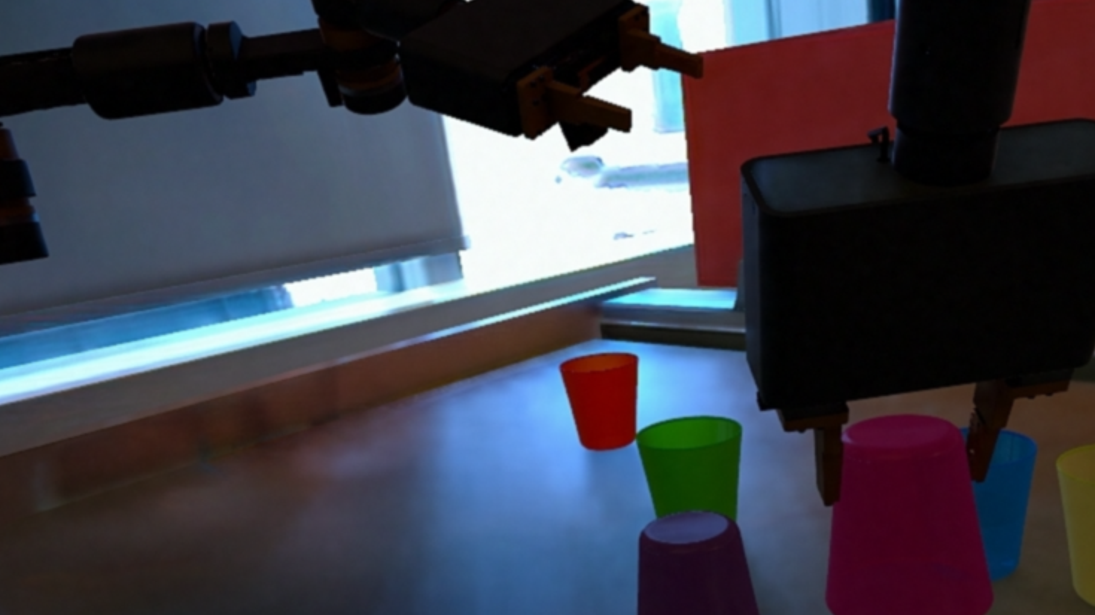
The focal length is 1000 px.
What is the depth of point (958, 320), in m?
0.382
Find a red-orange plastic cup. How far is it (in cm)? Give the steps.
Location: (613, 381)
Edge pixels: (569, 402), (637, 402)
Apparent size = 637 - 569 = 68 px
Real size ≈ 6.7 cm
Distance = focal length * real size / apparent size = 1000 * 6.7 / 68 = 98.5 cm
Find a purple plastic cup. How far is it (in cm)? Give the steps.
Location: (717, 600)
Edge pixels: (637, 603), (756, 603)
Apparent size = 756 - 637 = 119 px
Real size ≈ 6.7 cm
Distance = focal length * real size / apparent size = 1000 * 6.7 / 119 = 56.3 cm
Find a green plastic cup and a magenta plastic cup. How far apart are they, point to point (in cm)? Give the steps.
Green plastic cup: pixel (680, 481), depth ≈ 70.9 cm
Magenta plastic cup: pixel (924, 541), depth ≈ 43.8 cm
Offset across the image ≈ 10.6 cm
Depth offset = 70.9 - 43.8 = 27.1 cm
Distance = sqrt(offset across the image^2 + depth offset^2) = sqrt(10.6^2 + 27.1^2) = 29.1 cm
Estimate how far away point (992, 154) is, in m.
0.350
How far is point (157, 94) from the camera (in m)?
0.748
